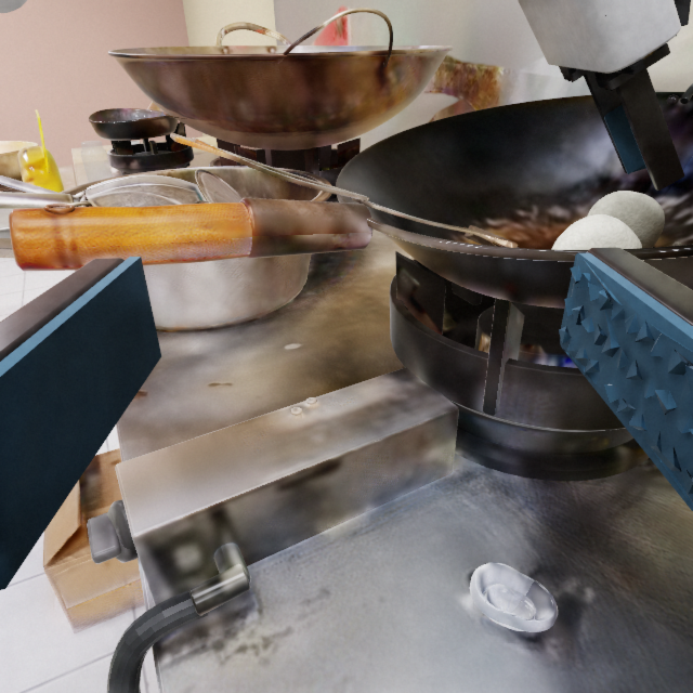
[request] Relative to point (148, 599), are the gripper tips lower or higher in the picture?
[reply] Higher
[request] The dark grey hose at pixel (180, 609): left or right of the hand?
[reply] Left
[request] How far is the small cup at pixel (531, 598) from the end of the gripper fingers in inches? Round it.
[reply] 12 inches
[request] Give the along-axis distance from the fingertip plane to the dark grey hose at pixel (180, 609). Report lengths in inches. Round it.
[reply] 4 inches
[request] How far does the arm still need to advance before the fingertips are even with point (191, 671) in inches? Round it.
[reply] 4 inches
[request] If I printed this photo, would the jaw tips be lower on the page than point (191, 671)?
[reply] No
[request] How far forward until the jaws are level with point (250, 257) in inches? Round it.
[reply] 9 inches
